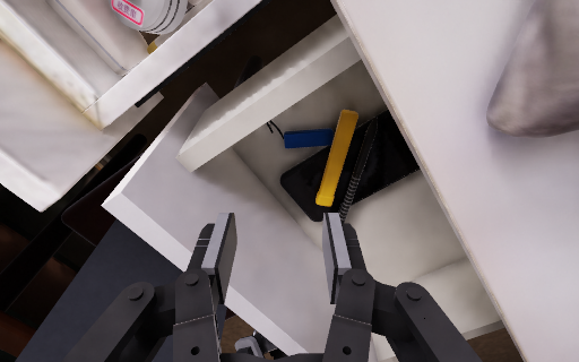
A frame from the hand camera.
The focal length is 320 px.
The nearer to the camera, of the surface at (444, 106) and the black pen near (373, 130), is the surface at (444, 106).
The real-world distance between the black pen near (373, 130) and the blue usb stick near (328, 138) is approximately 0.04m.
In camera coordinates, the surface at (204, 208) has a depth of 0.24m.
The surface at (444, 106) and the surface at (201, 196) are 0.19m apart.
